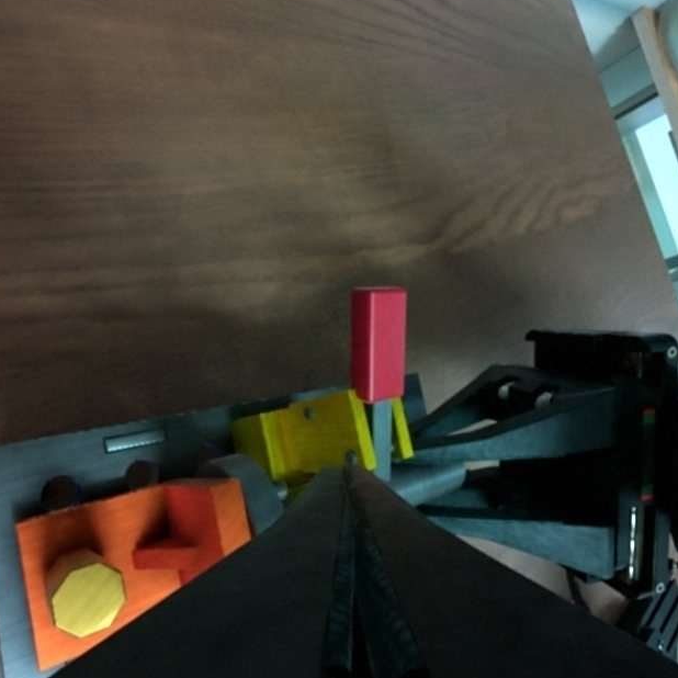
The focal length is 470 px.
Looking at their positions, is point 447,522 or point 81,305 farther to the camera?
point 81,305

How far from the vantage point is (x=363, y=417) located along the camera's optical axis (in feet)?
0.407

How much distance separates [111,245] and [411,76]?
1.116 feet

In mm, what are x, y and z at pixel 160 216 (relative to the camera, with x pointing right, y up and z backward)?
(-104, 70, -273)

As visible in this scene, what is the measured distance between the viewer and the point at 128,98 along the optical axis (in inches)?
11.01

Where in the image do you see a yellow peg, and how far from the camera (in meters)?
[92, 584], 0.107 meters

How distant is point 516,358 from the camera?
1.482 feet

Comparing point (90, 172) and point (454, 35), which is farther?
point (454, 35)

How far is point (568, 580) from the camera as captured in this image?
0.254 m

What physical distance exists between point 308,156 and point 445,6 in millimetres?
306

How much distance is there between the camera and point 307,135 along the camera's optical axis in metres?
0.359

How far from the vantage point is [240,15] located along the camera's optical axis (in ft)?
1.140

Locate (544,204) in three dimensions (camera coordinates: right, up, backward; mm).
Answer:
(234, 152, -555)

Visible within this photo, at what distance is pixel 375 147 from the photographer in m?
0.402

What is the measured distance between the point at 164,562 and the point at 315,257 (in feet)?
0.790

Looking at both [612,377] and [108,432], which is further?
[612,377]

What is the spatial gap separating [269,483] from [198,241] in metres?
0.198

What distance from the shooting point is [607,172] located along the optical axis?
2.248 feet
